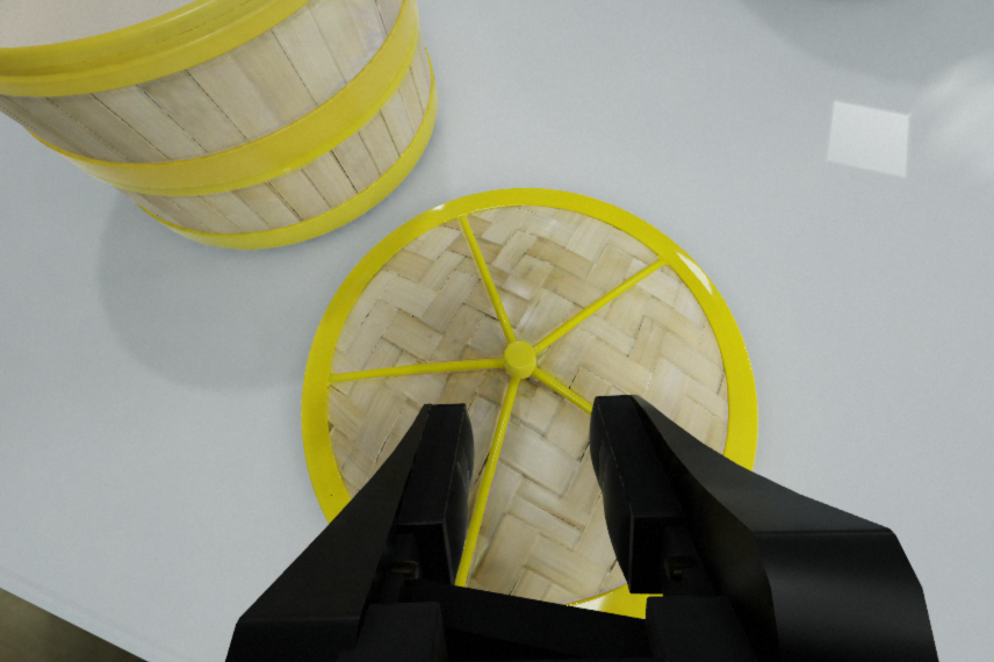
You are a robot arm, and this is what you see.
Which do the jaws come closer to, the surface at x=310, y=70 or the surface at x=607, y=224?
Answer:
surface at x=607, y=224
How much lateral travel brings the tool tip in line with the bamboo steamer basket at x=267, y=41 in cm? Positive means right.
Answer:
-9.9
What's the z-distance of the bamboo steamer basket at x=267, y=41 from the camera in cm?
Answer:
15.4
